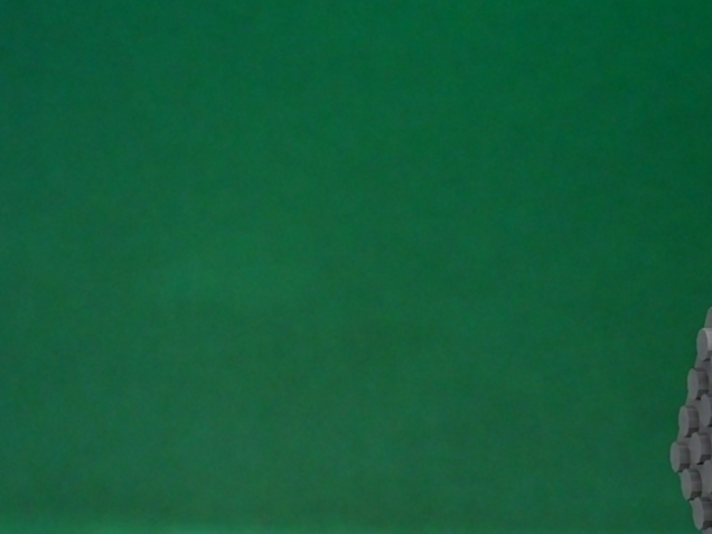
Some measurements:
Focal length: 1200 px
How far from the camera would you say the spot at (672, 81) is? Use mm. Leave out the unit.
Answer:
415
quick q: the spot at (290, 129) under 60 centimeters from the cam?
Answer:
Yep.
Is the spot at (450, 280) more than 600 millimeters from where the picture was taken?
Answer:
Nope.
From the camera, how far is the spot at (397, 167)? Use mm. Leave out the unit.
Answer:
400
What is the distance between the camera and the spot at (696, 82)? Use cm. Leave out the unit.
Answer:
41
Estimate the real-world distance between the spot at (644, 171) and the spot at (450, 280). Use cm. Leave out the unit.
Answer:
8
